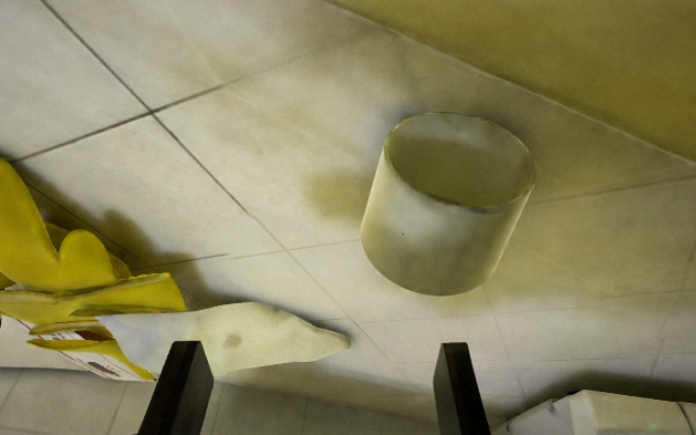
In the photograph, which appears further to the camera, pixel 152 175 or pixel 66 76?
pixel 152 175

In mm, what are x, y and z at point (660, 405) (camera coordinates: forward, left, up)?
(350, -254, -154)

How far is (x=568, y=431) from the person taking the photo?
0.366 meters

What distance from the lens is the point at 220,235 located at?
0.859ft

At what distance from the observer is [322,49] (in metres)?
0.155

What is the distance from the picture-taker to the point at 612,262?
0.243m

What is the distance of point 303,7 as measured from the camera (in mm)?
143

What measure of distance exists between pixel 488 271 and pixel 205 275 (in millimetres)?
208

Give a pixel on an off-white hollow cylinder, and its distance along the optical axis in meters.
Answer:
(438, 192), 0.207 meters

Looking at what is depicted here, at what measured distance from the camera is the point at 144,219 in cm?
25.6

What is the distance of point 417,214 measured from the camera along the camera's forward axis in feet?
0.487

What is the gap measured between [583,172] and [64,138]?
0.240 meters

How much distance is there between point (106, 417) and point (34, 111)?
421 millimetres

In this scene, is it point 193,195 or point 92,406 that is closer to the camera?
point 193,195

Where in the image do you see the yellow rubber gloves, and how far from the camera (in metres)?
(65, 282), 0.245 metres

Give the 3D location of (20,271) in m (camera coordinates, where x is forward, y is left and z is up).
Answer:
(0.238, 0.182, -0.030)

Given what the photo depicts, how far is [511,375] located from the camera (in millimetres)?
413

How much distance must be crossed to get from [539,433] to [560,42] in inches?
15.62

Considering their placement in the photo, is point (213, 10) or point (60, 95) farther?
point (60, 95)
